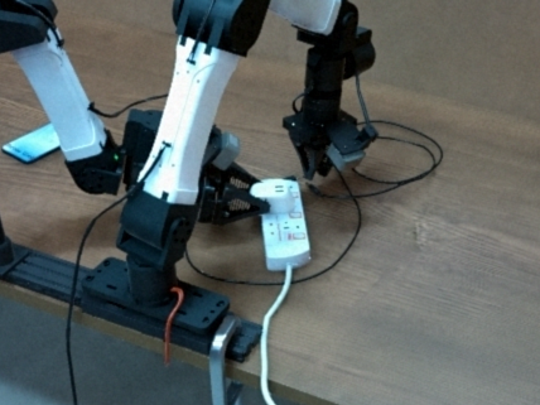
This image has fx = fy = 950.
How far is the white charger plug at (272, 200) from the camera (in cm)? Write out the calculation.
True size ≈ 4.8 cm
Opposite edges: (271, 183), (273, 214)
Apparent size = √((273 - 271)² + (214 - 183)²) = 31 px
Depth = focal length × true size / apparent size = 950 × 4.8 / 31 = 147.1 cm
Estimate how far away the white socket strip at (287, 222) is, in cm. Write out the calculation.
True size ≈ 6.2 cm
Opposite edges: (262, 226), (303, 221)
Apparent size = √((303 - 262)² + (226 - 221)²) = 41 px
Depth = focal length × true size / apparent size = 950 × 6.2 / 41 = 143.7 cm
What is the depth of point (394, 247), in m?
1.43
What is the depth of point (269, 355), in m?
1.25
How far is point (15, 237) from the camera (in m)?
1.43
